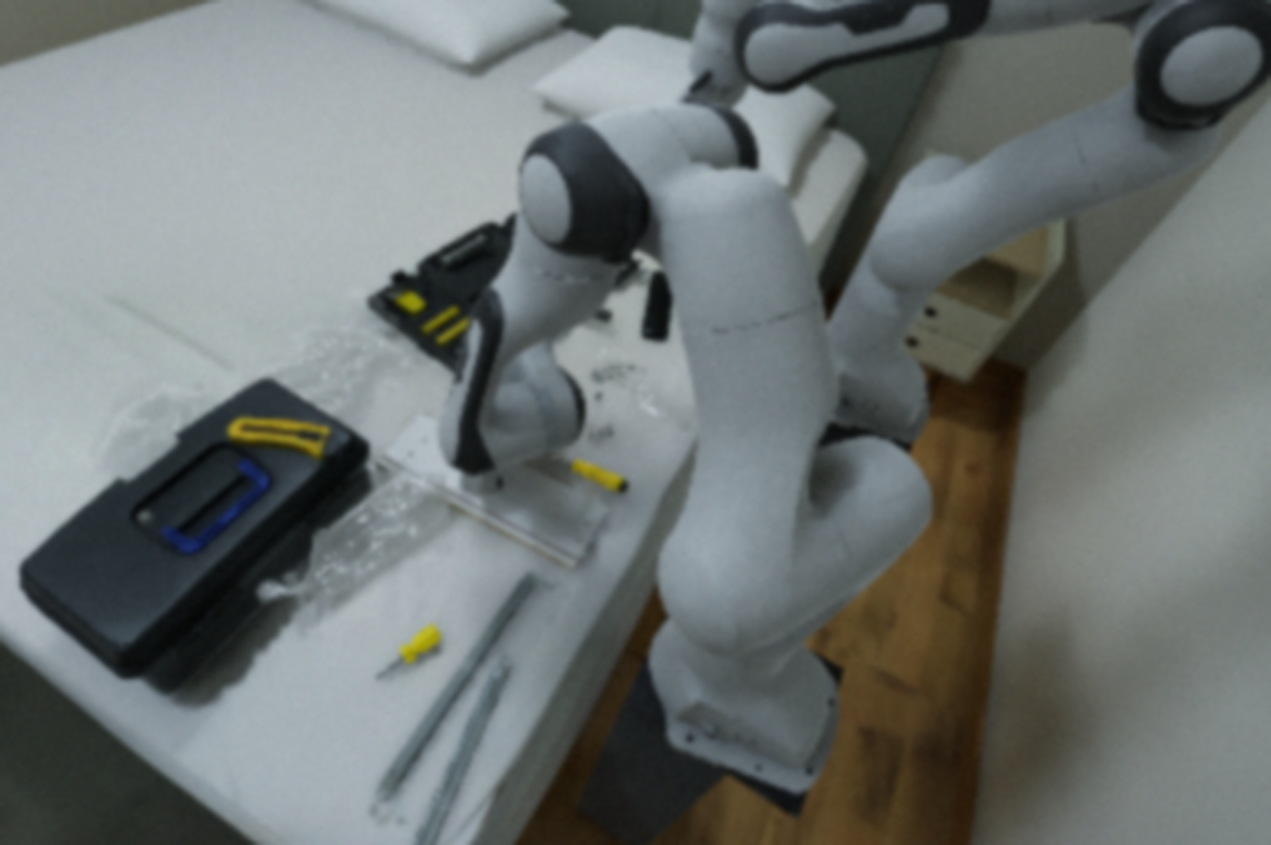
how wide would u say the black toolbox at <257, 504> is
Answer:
My estimate is 20.3 centimeters.
